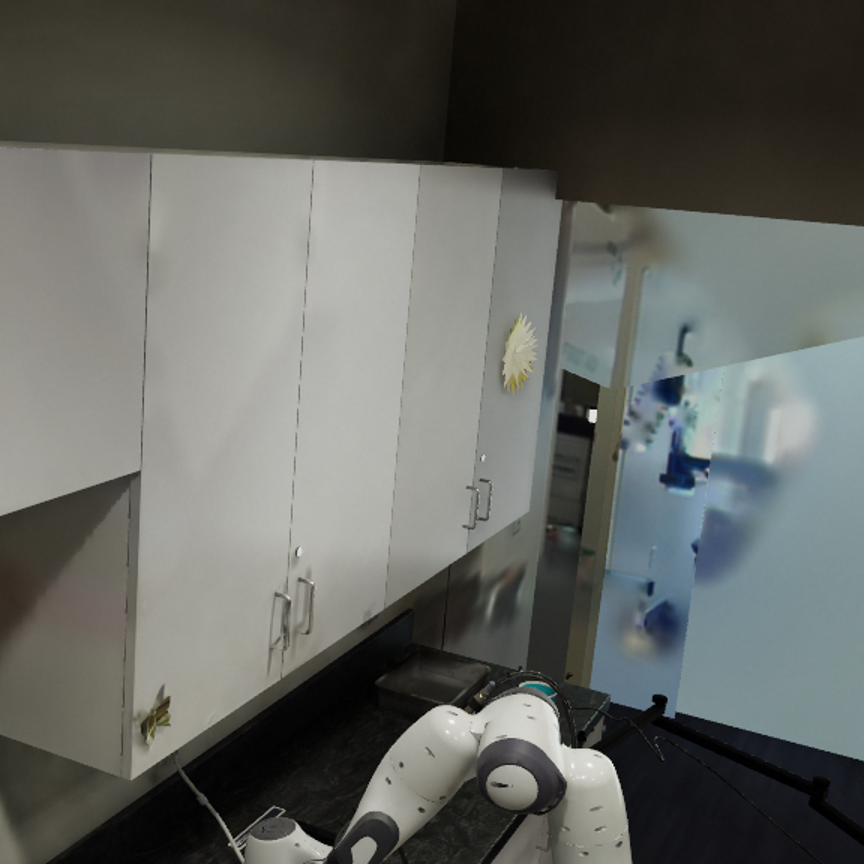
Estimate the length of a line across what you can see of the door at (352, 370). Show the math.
Actual size ~ 91.1 cm
Opposite edges: (336, 641), (366, 162)
Size in the image = sqrt((366 - 336)**2 + (641 - 162)**2) = 480 px
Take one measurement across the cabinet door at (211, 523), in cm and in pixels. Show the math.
Actual size ~ 90.8 cm
Opposite edges: (201, 731), (230, 156)
Size in the image = sqrt((230 - 201)**2 + (731 - 156)**2) = 576 px
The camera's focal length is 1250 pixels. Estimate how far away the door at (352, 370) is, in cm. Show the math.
Distance = focal length * actual size / size in the image = 1250 * 91.1 / 480 = 237.2 cm
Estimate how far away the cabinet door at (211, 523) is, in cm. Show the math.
Distance = focal length * actual size / size in the image = 1250 * 90.8 / 576 = 197.0 cm
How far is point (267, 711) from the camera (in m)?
2.890
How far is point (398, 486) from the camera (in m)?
2.568
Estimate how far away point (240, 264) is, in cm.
188.7
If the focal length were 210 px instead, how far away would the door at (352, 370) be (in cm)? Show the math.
Distance = focal length * actual size / size in the image = 210 * 91.1 / 480 = 39.9 cm
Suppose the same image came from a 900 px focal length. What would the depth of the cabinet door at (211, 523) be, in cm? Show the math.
Distance = focal length * actual size / size in the image = 900 * 90.8 / 576 = 141.9 cm
